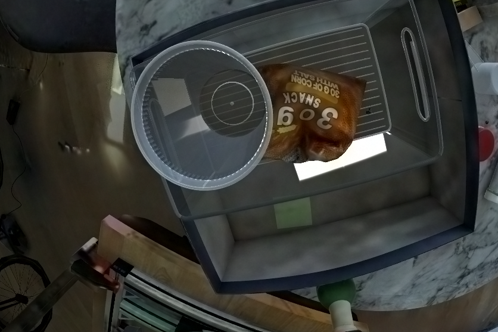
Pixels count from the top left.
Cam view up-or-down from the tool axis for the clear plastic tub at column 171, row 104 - up
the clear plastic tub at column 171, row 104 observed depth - 26 cm
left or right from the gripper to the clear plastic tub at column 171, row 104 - left
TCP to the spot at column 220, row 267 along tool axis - 19 cm
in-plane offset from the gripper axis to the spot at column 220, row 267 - left: 4 cm, down: 9 cm
